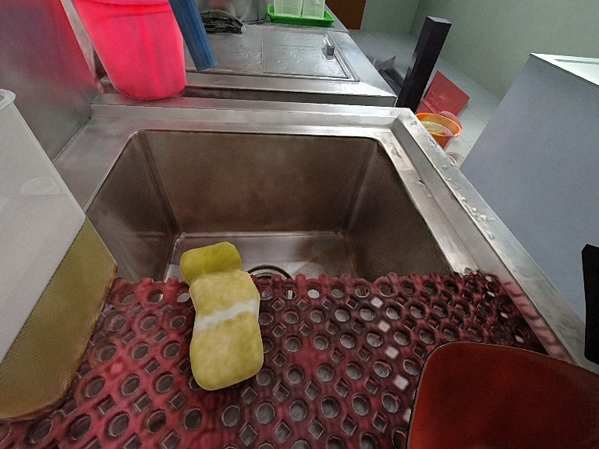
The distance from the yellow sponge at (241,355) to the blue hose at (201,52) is 228 mm.
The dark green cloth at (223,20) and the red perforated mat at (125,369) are 861 mm apart.
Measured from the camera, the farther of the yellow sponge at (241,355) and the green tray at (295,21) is the green tray.
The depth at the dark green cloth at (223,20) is 744 mm.
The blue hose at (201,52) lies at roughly 215 mm from the camera.
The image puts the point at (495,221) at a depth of 333 mm.
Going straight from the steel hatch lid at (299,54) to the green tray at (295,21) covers 316 mm.
